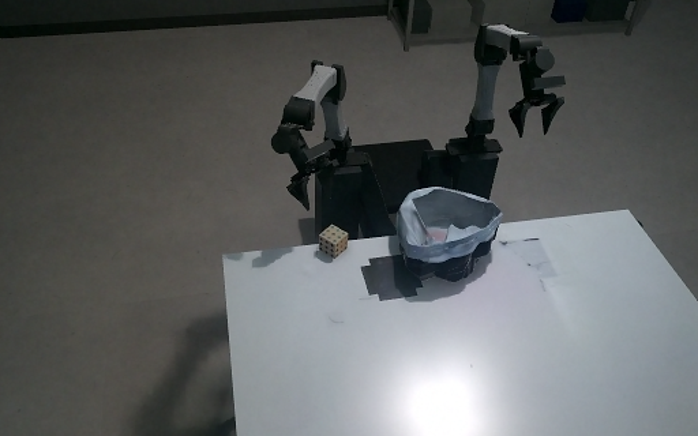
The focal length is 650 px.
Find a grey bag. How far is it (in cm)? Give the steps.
Pixel: (464, 235)
Edge pixels: (396, 224), (490, 248)
Size in pixels = sqrt((490 - 396)^2 + (248 - 224)^2) = 97 px
Actual size ≈ 25.9 cm
Distance = focal length * actual size / size in pixels = 650 * 25.9 / 97 = 173.6 cm
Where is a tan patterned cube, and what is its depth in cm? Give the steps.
Pixel: (333, 244)
Edge pixels: (320, 233), (346, 249)
Size in pixels = sqrt((346 - 320)^2 + (249 - 233)^2) = 31 px
Actual size ≈ 8.7 cm
Distance = focal length * actual size / size in pixels = 650 * 8.7 / 31 = 182.4 cm
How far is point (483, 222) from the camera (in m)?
1.87
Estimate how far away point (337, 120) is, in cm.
204.6
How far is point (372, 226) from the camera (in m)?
2.18
